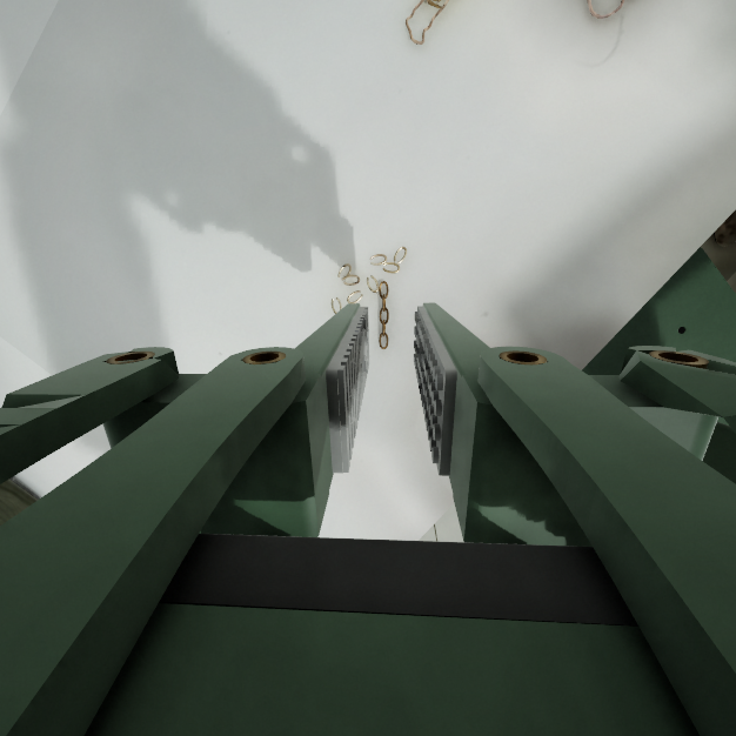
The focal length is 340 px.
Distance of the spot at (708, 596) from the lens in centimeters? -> 1.5 cm.
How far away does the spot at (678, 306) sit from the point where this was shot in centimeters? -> 55.4 cm.
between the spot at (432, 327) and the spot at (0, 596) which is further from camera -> The spot at (432, 327).
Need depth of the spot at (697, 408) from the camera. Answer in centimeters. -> 3.6 cm.
